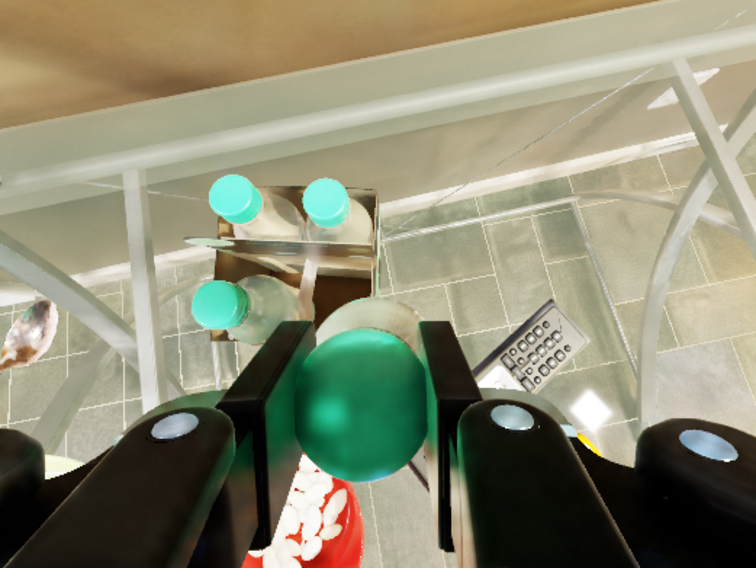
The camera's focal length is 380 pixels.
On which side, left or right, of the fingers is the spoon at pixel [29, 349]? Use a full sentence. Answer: Compared with the jaws, the spoon is off to the left.
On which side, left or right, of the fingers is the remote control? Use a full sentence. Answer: Compared with the jaws, the remote control is off to the right.
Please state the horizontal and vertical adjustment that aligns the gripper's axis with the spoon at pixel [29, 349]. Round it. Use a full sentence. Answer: Aligning the claw with the spoon at pixel [29, 349] in the tool frame takes 33 cm left and 10 cm down.
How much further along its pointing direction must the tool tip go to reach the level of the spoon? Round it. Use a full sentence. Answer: The approach depth from the fingertips to the spoon is about 26 cm.
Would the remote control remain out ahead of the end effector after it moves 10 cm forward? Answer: yes
